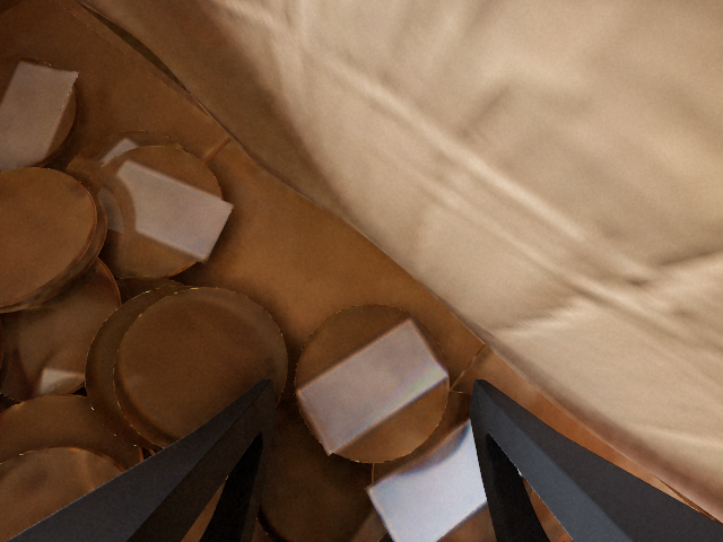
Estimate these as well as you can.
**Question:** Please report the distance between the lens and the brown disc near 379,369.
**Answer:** about 0.122 metres

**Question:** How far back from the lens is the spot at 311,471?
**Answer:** about 0.117 metres

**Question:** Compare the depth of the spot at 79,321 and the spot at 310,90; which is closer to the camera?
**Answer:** the spot at 310,90

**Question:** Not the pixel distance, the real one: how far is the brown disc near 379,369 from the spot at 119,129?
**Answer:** about 0.133 metres

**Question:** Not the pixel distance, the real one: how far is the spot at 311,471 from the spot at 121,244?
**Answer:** about 0.097 metres

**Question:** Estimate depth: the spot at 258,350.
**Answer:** about 0.120 metres

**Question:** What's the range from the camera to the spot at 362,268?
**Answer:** about 0.139 metres

